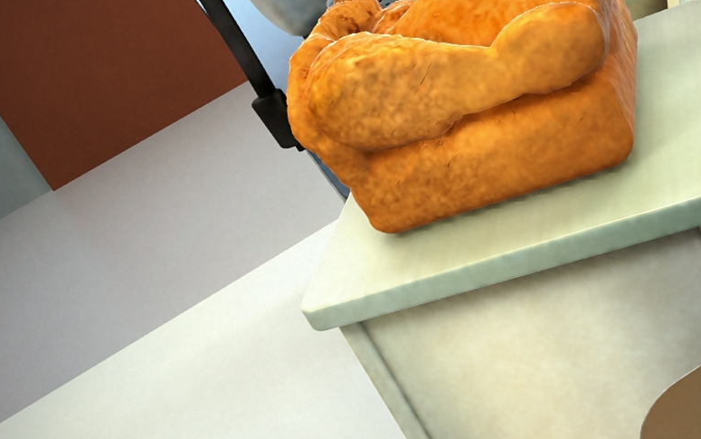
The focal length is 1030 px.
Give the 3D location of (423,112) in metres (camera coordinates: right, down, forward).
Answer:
(0.023, -0.033, 0.318)

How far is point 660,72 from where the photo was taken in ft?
1.20

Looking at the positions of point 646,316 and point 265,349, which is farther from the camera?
point 265,349

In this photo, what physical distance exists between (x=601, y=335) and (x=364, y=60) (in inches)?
4.57

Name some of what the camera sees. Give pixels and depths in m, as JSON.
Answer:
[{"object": "orange toy", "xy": [542, 42], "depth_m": 0.296}]

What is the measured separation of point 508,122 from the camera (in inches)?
12.54

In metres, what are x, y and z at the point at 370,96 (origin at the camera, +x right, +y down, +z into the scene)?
(0.006, -0.038, 0.319)

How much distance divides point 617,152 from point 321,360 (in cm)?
173.6

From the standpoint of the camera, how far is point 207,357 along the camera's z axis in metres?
2.27

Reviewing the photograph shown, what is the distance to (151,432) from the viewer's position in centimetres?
210.8

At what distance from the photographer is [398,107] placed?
319mm

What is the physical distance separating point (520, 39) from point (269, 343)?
1.93m

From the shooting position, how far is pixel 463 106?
12.38 inches

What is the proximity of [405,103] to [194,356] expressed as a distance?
6.732 ft

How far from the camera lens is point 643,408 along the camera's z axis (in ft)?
1.12

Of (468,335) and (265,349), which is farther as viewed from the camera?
(265,349)

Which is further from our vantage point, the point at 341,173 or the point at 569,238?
the point at 341,173

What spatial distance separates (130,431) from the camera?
2154mm
